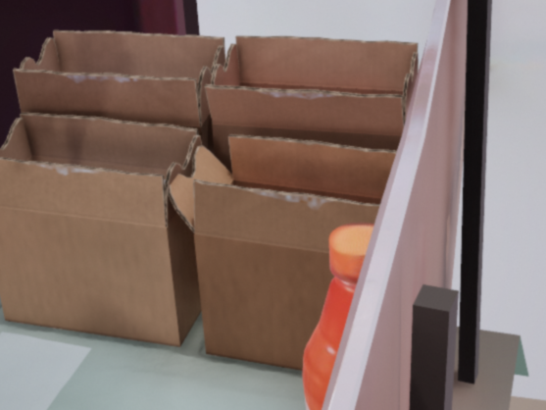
In three-dimensional space, how far apart are the brown box @ (48, 201) and pixel (315, 111)?
roughly 27.5 cm
Does the gap between the lens and the brown box @ (48, 201) exceed 200 cm?
no
Where along the depth axis is pixel (39, 280), counting from the camera?
roughly 119.7 cm
